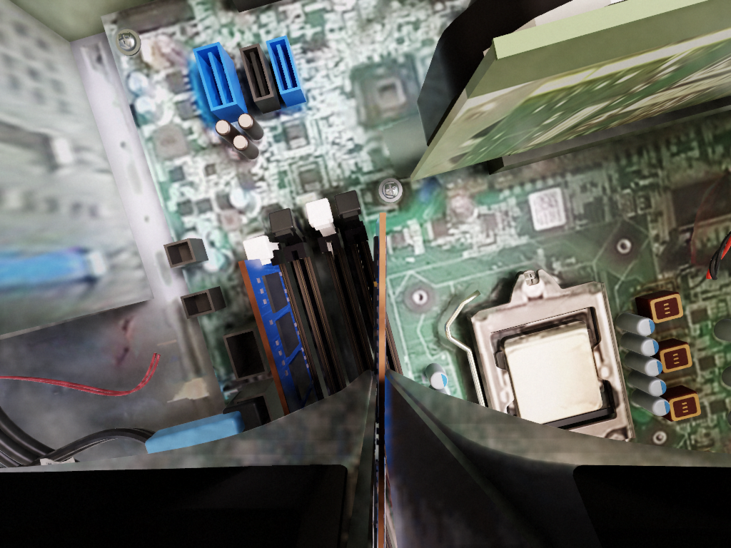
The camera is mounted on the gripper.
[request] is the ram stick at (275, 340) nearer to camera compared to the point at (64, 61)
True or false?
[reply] True
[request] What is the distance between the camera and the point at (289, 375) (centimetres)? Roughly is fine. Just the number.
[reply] 9
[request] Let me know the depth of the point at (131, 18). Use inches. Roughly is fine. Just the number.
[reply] 4
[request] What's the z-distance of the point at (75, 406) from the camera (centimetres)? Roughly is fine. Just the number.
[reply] 12
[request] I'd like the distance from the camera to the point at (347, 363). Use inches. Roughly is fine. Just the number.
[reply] 4
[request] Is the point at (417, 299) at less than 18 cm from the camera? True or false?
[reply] True
